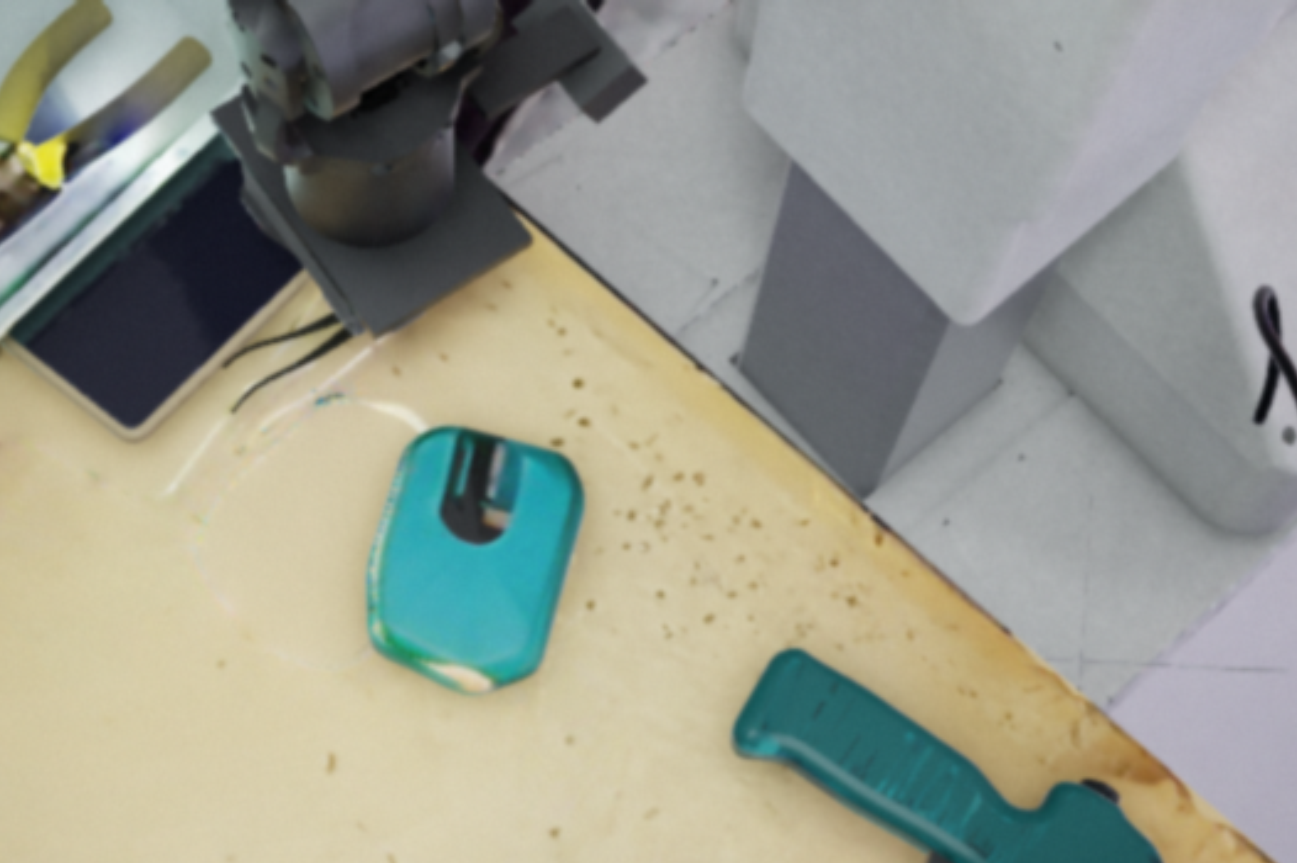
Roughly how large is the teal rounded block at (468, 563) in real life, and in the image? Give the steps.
Physical size: about 9.5 cm
Edge pixels: (435, 682), (504, 437)
Size in pixels = sqrt((504 - 435)^2 + (682 - 437)^2) = 255 px
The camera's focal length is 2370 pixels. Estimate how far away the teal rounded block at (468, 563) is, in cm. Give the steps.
Distance from the camera = focal length * physical size / size in pixels = 2370 * 9.5 / 255 = 88.3 cm
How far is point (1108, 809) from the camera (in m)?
0.842
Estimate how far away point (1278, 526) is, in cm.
144.2
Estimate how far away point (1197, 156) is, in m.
1.299
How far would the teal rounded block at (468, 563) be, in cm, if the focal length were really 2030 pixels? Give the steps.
Distance from the camera = focal length * physical size / size in pixels = 2030 * 9.5 / 255 = 75.6 cm
